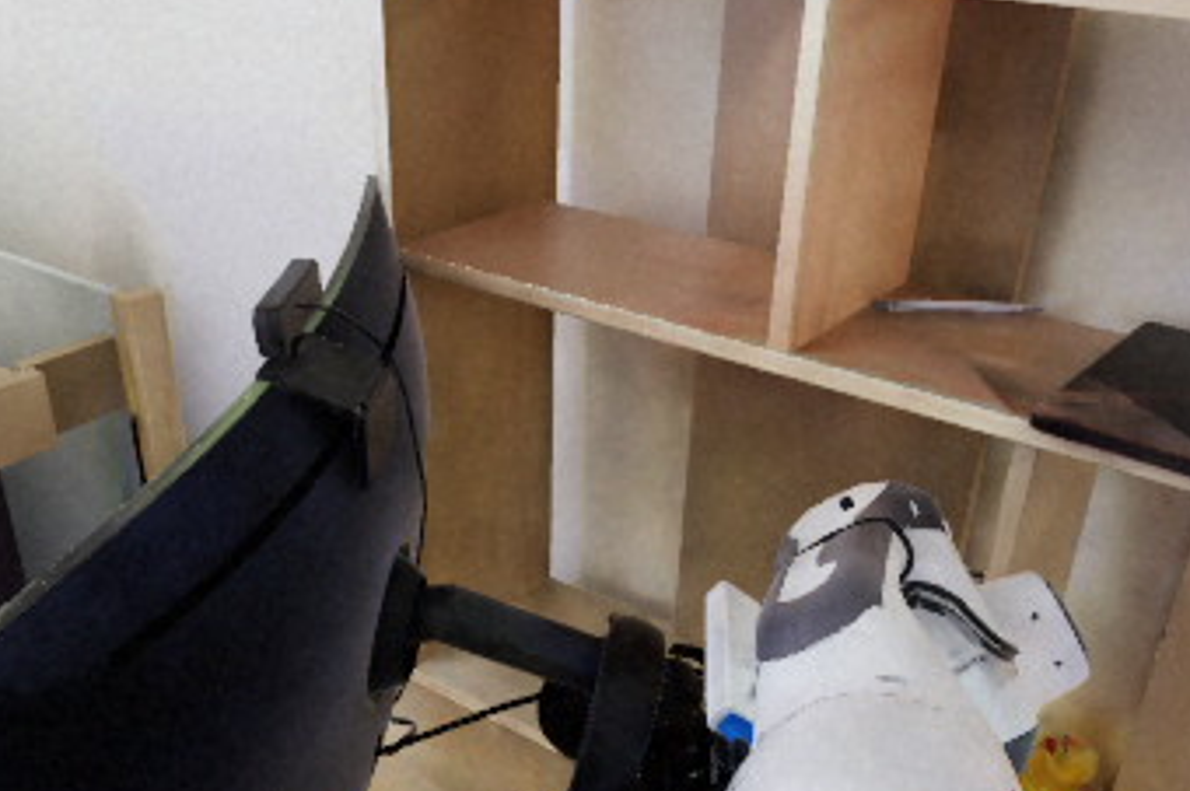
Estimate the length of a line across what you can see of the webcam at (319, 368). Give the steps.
Actual size ~ 12.5 cm
Endpoints: (266, 292), (384, 461)
Apparent size = sqrt((384 - 266)**2 + (461 - 292)**2) = 206 px
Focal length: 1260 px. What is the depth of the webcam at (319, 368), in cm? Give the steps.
Distance = focal length * actual size / apparent size = 1260 * 12.5 / 206 = 76.5 cm
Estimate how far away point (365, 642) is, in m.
0.82
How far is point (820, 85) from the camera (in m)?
0.86
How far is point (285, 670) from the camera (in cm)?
69.7
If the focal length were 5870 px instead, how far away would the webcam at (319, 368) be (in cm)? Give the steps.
Distance = focal length * actual size / apparent size = 5870 * 12.5 / 206 = 356.2 cm
